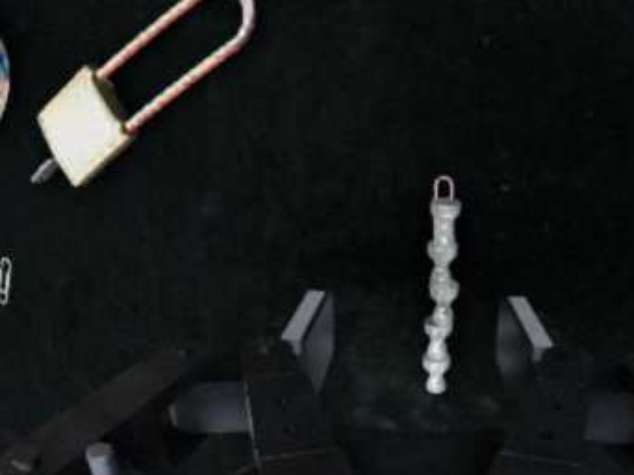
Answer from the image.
### How far is the bulging rod located at (440, 279) from where the picture was taken? Round it.
Approximately 18 cm.

### Depth estimate for the padlock located at (99, 134), please. Round it.
Approximately 19 cm.

### I need the actual distance from the padlock located at (99, 134) to the surface at (329, 273), not the on-screen one. Round it.
Approximately 11 cm.

### Depth ordering question: the surface at (45, 396) in front of the surface at (518, 52) relative to the camera? Reply YES or NO.
NO.

### Determine whether the surface at (568, 373) or the surface at (597, 318) is closer to the camera.
The surface at (568, 373).

### How far from the camera would you say the surface at (329, 273) is? Round it.
Approximately 20 cm.

### Quick one: depth of the surface at (167, 357)? Round it.
Approximately 11 cm.

